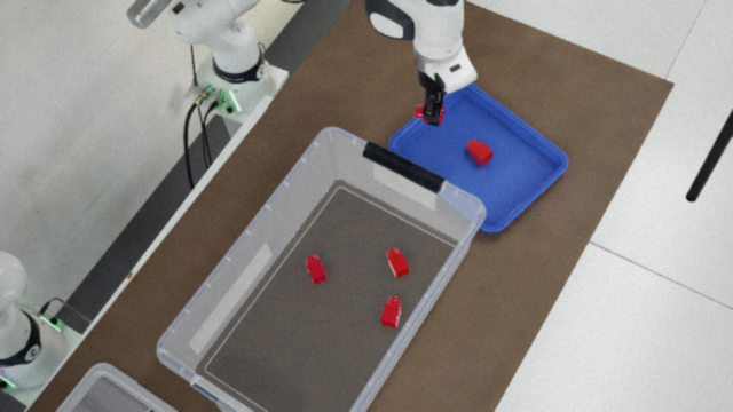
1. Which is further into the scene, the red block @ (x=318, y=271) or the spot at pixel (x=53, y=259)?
spot at pixel (x=53, y=259)
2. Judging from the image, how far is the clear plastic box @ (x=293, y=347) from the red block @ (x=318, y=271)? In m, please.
0.16
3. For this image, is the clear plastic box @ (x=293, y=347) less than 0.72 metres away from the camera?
no
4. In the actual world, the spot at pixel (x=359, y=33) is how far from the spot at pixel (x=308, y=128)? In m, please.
0.30
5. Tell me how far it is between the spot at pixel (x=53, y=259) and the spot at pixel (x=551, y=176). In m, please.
1.51
